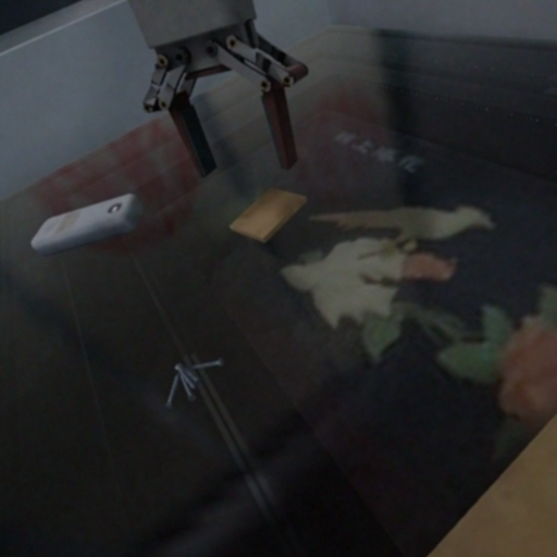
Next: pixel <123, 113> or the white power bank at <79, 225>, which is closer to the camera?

Should be the white power bank at <79, 225>.

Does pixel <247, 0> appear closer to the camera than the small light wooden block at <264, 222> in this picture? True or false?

True

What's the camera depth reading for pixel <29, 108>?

I'd estimate 30.0 inches.

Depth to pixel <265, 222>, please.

17.8 inches or so.

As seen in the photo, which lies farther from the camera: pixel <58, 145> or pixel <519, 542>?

It would be pixel <58, 145>.

